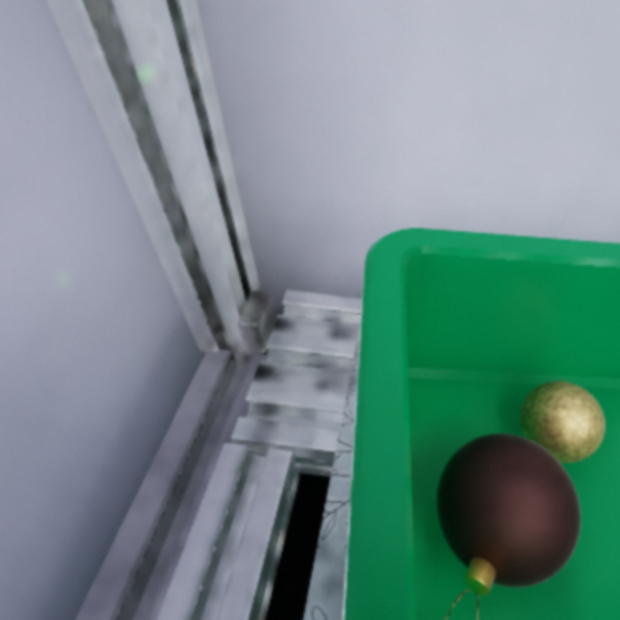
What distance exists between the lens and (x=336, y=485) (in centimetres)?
15.1

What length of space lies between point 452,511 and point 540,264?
0.080m

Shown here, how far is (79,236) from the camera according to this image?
0.157m

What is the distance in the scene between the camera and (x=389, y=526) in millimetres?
78

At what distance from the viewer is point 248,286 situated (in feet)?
0.755

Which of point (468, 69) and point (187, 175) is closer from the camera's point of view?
point (468, 69)

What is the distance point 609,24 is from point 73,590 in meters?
0.272

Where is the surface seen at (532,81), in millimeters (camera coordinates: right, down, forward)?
(80, -81, 137)

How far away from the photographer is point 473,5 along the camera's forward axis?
0.418 feet

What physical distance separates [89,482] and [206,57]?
160mm

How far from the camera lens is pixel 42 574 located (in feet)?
0.533

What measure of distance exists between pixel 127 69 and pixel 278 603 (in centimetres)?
19.9

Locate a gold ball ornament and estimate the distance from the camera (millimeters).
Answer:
(579,423), 121 millimeters

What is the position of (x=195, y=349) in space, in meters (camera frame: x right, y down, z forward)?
(-0.057, 0.021, 0.247)

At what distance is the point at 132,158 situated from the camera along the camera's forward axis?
0.163 metres

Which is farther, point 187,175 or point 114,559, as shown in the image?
point 114,559

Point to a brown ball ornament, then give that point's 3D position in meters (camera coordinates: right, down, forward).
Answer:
(511, 513), at (0.051, 0.050, 0.097)

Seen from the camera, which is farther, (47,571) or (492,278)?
(47,571)

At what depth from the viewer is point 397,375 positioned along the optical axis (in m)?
0.099
